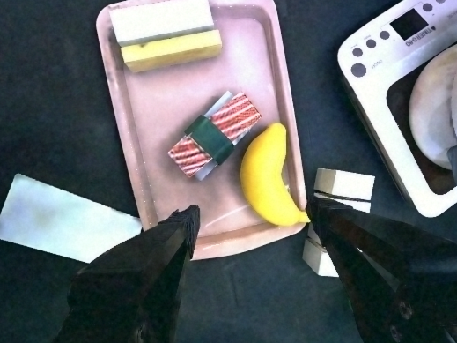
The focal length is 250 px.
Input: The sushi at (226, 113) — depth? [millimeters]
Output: 193 millimetres.
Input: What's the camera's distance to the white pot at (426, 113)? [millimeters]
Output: 192 millimetres.
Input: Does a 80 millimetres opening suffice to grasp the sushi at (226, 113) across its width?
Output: Yes.
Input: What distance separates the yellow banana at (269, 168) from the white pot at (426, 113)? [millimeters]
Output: 128 millimetres.
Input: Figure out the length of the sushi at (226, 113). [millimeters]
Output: 76 millimetres.
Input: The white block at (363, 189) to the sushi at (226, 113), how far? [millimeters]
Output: 132 millimetres.
